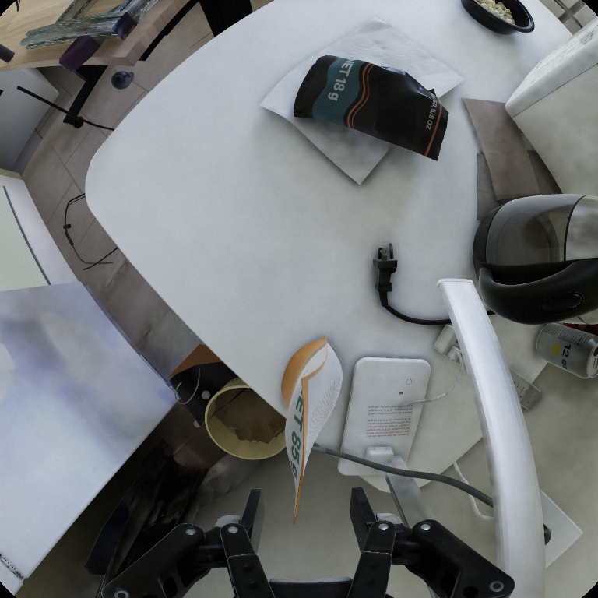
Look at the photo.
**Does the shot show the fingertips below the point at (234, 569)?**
no

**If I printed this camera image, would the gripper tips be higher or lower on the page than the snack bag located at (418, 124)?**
lower

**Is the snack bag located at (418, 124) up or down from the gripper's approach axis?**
up

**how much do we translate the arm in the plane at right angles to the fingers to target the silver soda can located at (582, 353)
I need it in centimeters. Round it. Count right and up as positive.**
+39, +5

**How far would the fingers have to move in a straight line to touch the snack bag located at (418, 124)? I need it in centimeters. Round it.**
36

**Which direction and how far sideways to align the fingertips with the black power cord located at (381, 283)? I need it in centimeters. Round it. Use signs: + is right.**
+9

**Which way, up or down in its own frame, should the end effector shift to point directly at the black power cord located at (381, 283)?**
up

